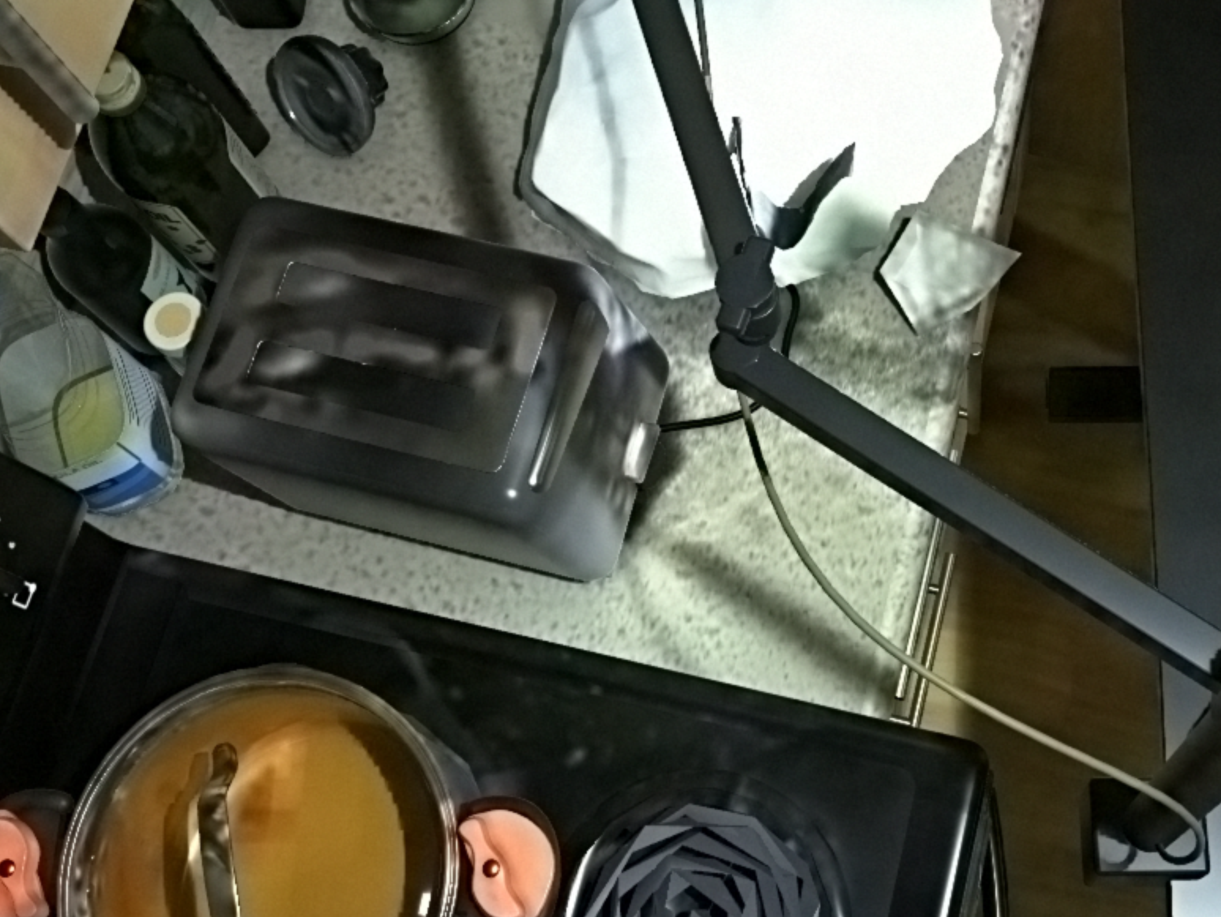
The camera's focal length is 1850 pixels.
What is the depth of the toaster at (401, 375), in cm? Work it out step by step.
True span ≈ 30.0 cm
Endpoints: (202, 326), (657, 440)
Span in pixels = √((657 - 202)² + (440 - 326)²) = 469 px
Depth = focal length · true span / span in pixels = 1850 · 30.0 / 469 = 118.3 cm
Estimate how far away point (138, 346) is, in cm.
132.3
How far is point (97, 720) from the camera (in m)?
1.198
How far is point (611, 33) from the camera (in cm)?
123.6
